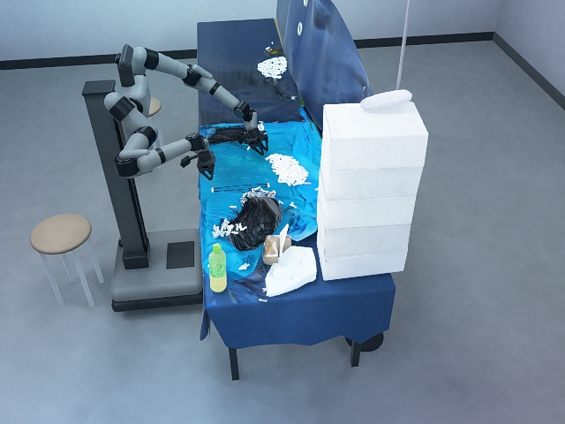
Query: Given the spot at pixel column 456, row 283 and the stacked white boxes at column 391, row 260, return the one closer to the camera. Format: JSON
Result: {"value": "stacked white boxes at column 391, row 260"}
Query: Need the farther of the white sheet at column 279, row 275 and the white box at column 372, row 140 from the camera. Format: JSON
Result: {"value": "white sheet"}
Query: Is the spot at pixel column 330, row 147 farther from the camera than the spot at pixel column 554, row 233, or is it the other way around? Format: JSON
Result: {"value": "spot at pixel column 554, row 233"}
